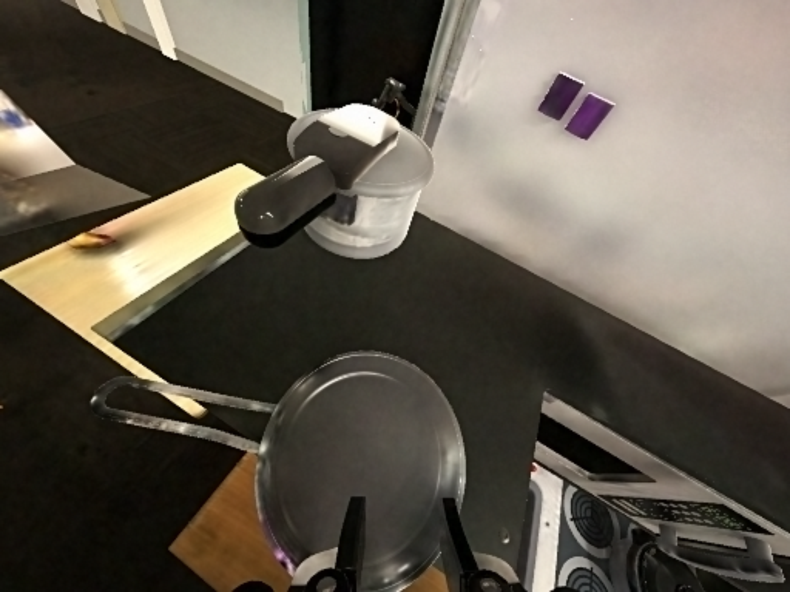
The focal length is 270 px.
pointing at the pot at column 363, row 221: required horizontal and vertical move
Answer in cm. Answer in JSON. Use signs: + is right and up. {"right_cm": -3.0, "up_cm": 17.3}
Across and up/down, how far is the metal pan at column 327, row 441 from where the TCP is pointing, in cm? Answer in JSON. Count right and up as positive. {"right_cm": -4.8, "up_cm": 0.9}
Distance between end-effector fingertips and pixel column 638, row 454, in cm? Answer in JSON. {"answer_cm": 25.7}
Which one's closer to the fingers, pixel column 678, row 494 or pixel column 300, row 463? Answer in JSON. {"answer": "pixel column 300, row 463"}
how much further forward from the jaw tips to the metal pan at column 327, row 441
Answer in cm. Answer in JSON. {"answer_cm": 5.7}
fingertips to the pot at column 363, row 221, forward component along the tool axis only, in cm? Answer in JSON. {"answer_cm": 8.7}
